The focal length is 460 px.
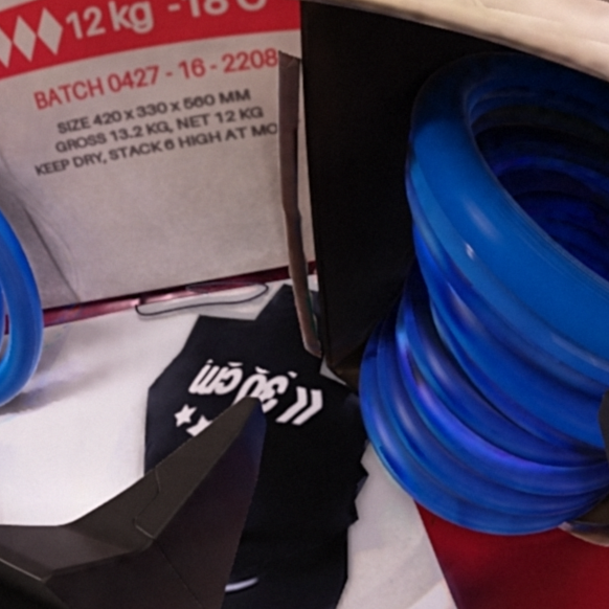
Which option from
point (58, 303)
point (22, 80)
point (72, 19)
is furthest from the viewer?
point (58, 303)

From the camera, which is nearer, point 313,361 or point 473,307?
point 473,307

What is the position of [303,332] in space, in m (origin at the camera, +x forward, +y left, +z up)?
(0.401, 0.001, -0.024)

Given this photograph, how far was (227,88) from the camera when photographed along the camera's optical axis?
0.357 metres

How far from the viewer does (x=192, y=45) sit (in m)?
0.322

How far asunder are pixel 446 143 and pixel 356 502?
31.7 centimetres

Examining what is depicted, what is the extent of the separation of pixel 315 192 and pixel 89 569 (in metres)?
0.236

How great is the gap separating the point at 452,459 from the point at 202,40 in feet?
1.302

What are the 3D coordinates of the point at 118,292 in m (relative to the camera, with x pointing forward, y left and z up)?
(0.517, 0.221, 0.007)

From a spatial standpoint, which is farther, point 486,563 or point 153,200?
point 153,200

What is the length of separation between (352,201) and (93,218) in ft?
0.937

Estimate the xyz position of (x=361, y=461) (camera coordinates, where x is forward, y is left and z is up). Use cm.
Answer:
(40.9, -4.8, -14.8)

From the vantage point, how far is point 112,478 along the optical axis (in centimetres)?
40.6

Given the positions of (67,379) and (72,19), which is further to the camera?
(67,379)

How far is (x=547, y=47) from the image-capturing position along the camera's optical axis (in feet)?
0.324

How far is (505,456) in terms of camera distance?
0.327 metres

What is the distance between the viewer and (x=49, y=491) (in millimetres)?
396

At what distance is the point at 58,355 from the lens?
1.578 ft

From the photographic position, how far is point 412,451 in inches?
14.50

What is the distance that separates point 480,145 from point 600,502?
35.3cm

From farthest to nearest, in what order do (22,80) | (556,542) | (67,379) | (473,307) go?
(67,379), (556,542), (22,80), (473,307)

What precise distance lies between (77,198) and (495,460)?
441mm

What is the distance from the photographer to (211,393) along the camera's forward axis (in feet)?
1.435
